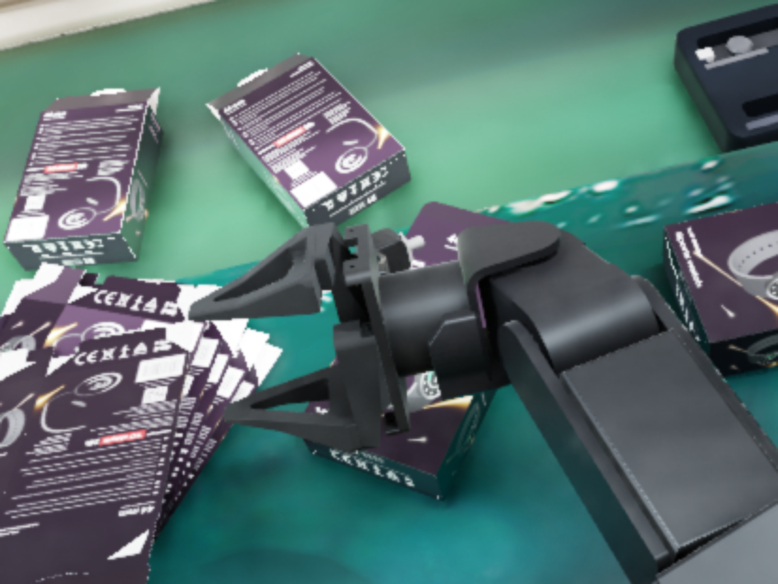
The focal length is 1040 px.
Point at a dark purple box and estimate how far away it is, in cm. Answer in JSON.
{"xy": [64, 221], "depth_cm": 86.8}
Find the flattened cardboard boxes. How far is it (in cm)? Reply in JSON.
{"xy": [16, 539], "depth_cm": 59.1}
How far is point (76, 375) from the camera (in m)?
0.709
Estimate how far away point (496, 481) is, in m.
0.684
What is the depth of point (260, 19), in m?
1.045
